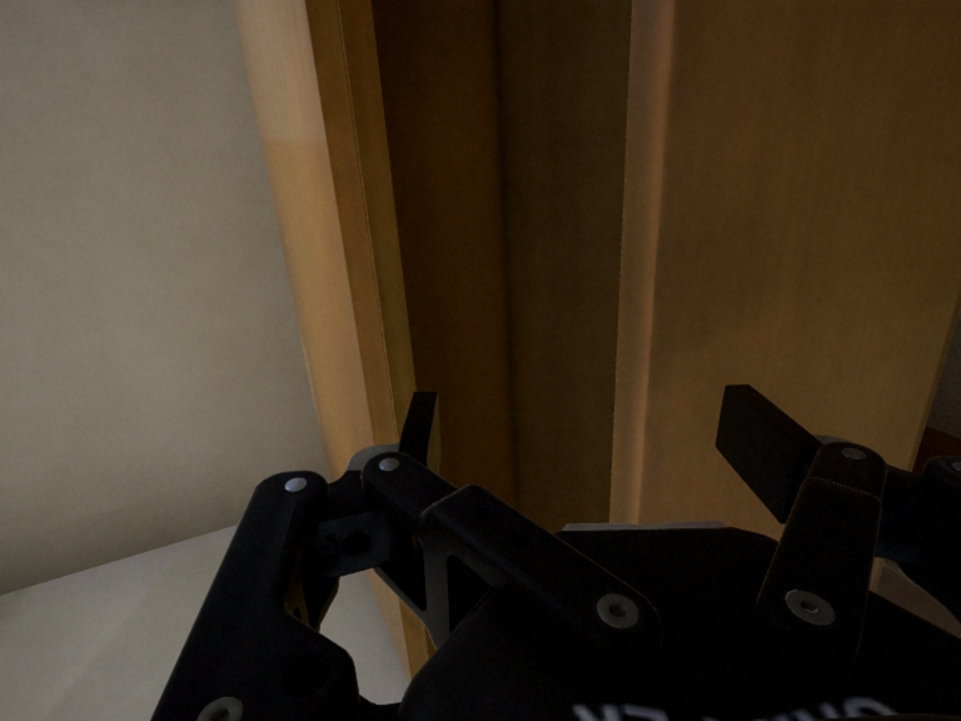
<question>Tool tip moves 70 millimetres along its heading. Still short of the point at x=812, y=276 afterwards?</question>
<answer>No.</answer>
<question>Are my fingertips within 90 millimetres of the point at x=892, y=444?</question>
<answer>No.</answer>
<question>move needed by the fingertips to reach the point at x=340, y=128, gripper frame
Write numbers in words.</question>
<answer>Left one hundred twenty millimetres / up ninety-two millimetres / forward two hundred thirty-nine millimetres.</answer>
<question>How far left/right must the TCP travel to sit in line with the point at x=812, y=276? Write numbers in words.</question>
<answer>Right one hundred one millimetres.</answer>
